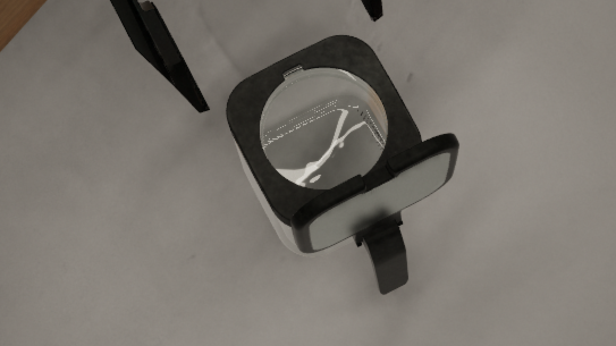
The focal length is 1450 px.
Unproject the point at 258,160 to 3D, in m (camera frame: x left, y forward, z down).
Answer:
(0.022, 0.645, -0.006)

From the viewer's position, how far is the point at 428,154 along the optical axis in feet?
1.834

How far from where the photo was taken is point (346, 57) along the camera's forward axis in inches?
25.85

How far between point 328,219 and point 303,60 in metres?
0.109

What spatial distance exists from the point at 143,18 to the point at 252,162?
8.2cm

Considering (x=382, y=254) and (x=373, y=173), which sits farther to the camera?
(x=382, y=254)

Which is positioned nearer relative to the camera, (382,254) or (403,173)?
(403,173)

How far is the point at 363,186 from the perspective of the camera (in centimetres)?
55.6

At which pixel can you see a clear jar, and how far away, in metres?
(304, 141), 0.724 metres

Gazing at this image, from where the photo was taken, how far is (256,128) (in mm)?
649

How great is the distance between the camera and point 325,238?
1.975 ft

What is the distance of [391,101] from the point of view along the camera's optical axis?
0.650 meters

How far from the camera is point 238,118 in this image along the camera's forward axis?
0.651m

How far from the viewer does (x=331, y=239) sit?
2.003 ft

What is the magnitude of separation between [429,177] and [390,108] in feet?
0.213

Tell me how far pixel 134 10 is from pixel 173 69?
30mm

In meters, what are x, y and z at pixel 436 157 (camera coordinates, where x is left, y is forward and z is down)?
(-0.050, 0.566, -0.006)

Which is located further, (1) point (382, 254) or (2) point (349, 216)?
(1) point (382, 254)
